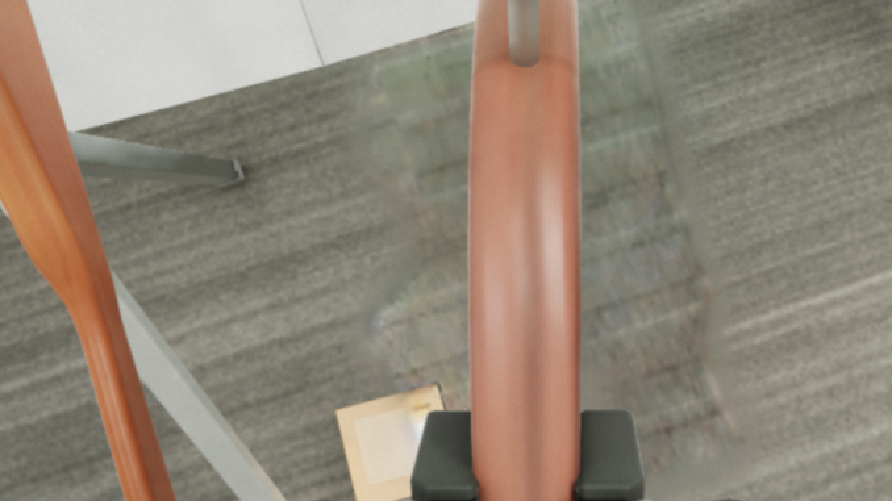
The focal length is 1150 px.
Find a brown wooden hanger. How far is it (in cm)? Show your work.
Pixel: (530, 78)
Edge pixels: (468, 305), (581, 305)
Size in the image = 581 - 468 = 113 px
Real size ≈ 1.3 cm
Distance = focal length * real size / size in the image = 1150 * 1.3 / 113 = 13.2 cm
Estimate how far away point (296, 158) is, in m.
1.454
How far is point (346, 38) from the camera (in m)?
1.448
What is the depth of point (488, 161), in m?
0.132
